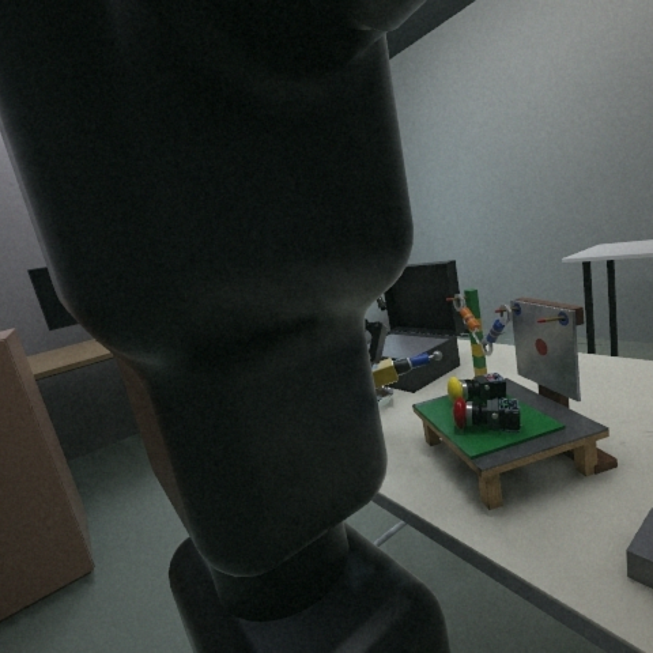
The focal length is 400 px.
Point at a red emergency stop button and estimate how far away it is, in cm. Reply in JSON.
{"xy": [497, 416], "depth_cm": 49.3}
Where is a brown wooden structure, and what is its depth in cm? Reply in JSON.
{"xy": [596, 461], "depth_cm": 49.5}
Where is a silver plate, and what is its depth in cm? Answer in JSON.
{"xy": [540, 359], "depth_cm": 56.2}
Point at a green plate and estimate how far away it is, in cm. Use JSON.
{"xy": [471, 446], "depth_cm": 48.4}
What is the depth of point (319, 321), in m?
0.23
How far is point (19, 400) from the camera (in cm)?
133.2
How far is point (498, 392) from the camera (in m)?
0.58
